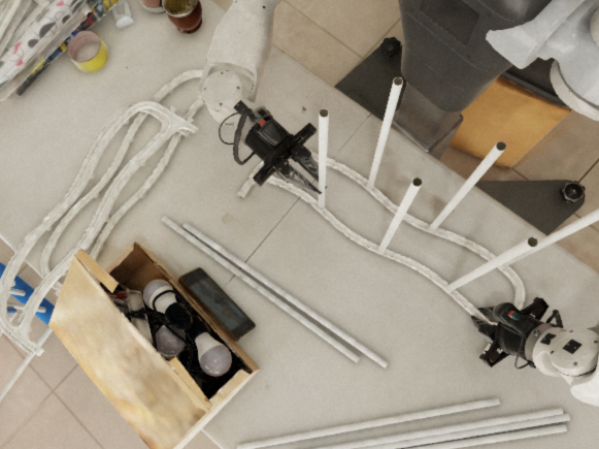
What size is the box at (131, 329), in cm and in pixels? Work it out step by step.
Actual size ≈ 36.8 cm
Edge pixels: (70, 264), (212, 416)
Size in the image = sqrt((212 - 70)^2 + (416 - 264)^2) = 208 px
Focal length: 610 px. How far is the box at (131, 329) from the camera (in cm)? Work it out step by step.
Distance from the camera = focal length * actual size / size in the image = 610 * 36.8 / 208 = 107.9 cm
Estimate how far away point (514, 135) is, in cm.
169.0
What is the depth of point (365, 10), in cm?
211.1
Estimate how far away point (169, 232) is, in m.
1.317
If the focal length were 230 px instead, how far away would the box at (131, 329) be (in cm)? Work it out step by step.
Distance from the camera = focal length * actual size / size in the image = 230 * 36.8 / 208 = 40.7 cm
